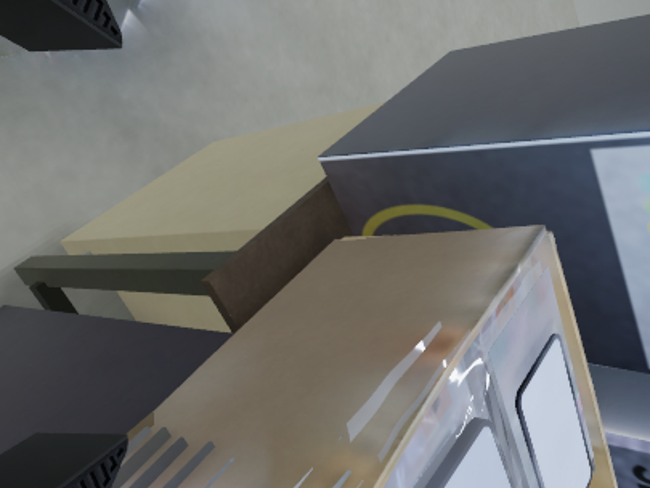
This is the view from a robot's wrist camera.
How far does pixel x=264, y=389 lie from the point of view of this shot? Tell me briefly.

In this image, the depth of pixel x=264, y=389 is roughly 42.0 centimeters.

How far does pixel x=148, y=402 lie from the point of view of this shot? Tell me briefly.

In this image, the depth of pixel x=148, y=402 is roughly 53.5 centimeters.

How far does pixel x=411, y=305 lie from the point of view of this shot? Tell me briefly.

In this image, the depth of pixel x=411, y=305 is roughly 43.6 centimeters.

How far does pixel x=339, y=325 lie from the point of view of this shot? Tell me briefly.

In this image, the depth of pixel x=339, y=325 is roughly 45.6 centimeters.

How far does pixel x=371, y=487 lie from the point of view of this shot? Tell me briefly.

In this image, the depth of pixel x=371, y=487 is roughly 29.7 centimeters.

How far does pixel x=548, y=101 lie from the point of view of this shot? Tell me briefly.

In this image, the depth of pixel x=548, y=101 is roughly 55.1 centimeters.

